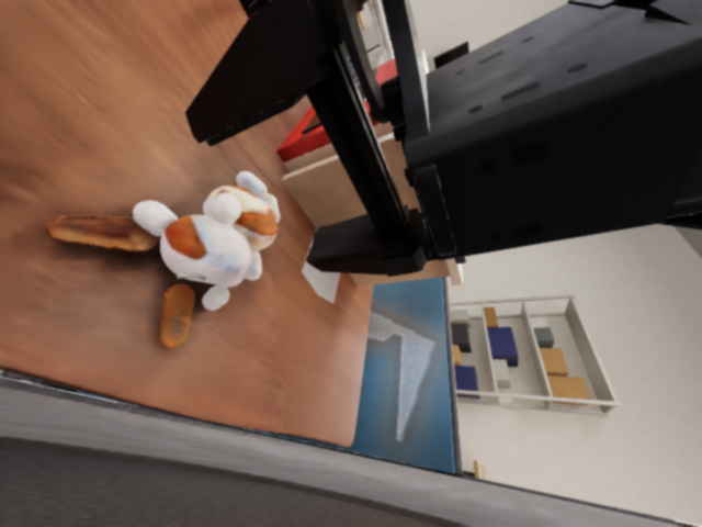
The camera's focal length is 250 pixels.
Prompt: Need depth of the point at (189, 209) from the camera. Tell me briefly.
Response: Maybe 11.4 cm.

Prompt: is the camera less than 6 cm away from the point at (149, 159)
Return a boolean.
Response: false

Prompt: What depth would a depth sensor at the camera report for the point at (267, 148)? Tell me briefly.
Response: About 16.8 cm.

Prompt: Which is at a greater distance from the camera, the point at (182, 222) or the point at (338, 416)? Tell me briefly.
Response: The more distant is the point at (338, 416).

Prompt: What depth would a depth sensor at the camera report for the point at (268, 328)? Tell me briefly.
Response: 14.6 cm from the camera.

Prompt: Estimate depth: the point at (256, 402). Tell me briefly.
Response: That's 13.1 cm.

